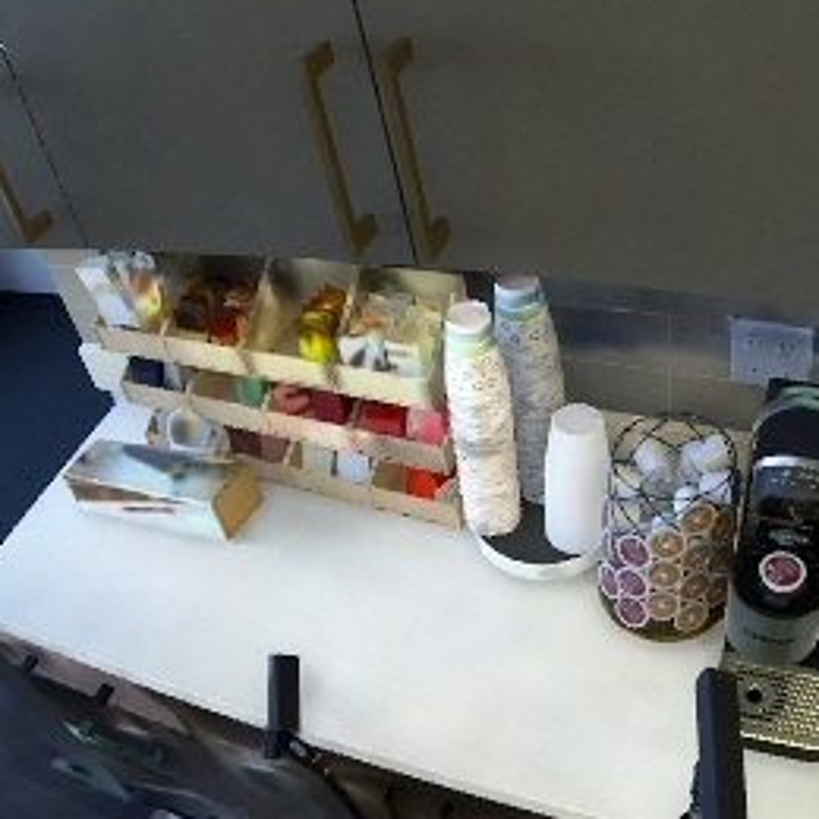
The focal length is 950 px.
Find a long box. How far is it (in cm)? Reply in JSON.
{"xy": [149, 474], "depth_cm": 167.5}
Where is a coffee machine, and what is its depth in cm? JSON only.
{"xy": [811, 499], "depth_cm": 89.0}
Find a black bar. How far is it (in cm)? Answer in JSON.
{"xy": [285, 694], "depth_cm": 123.5}
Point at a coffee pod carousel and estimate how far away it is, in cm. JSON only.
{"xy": [688, 565], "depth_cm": 114.9}
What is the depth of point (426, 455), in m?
1.409
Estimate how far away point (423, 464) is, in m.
1.429
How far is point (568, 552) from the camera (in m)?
1.393
